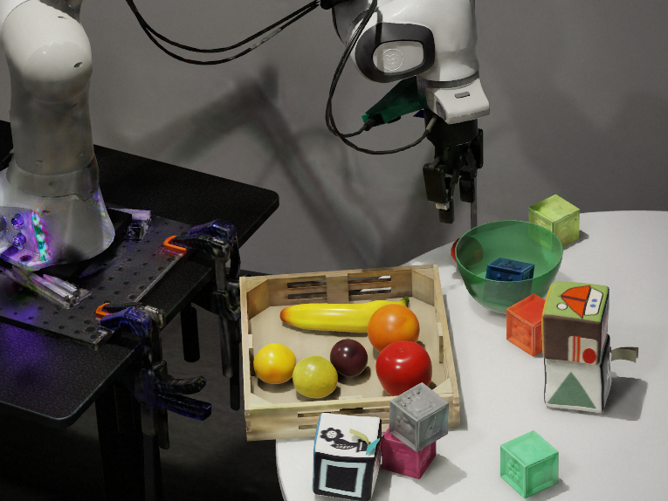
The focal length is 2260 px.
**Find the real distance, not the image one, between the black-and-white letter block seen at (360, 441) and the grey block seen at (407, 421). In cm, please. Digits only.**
7

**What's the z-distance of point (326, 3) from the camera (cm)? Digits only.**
314

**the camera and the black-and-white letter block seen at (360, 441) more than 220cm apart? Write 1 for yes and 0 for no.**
1

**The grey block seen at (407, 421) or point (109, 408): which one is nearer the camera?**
grey block seen at (407, 421)

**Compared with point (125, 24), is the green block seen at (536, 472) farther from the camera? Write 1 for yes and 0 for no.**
0

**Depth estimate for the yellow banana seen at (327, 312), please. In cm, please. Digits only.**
314

